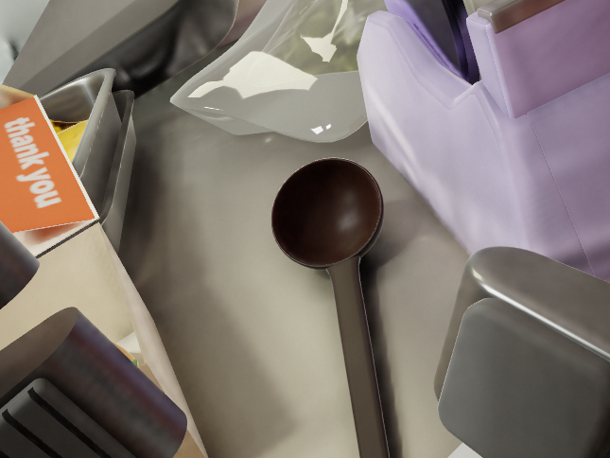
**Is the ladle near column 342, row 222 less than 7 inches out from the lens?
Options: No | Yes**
No

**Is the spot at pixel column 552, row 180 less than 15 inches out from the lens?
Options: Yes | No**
Yes

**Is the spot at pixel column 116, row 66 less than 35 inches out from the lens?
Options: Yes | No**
Yes

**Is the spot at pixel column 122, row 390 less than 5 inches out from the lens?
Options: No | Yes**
Yes

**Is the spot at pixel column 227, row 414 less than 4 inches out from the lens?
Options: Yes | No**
No

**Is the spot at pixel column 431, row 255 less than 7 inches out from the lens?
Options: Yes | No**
No

